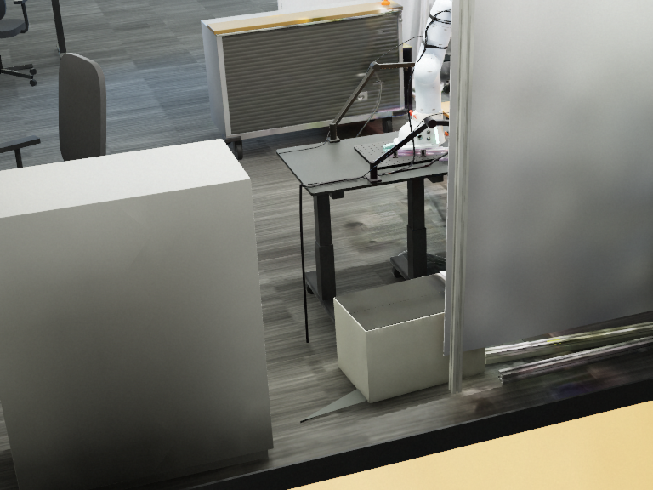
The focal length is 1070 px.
> Estimate how far from the lens point (446,150) is. Tell me briefly.
Point (446,150) sits about 15.2 feet away.
> Which is closer: point (428,358), point (286,243)? Tell me briefly.
Point (428,358) is closest.
> From this vantage point, how far off is point (277,320)? Tell me briefly.
16.1 feet, roughly.
> Am I right that point (352,302) is closer to the camera than point (254,339), or not? Return a boolean.
false
> What depth does the camera see point (273,459) at? Tell me briefly.
I'd estimate 12.9 feet.
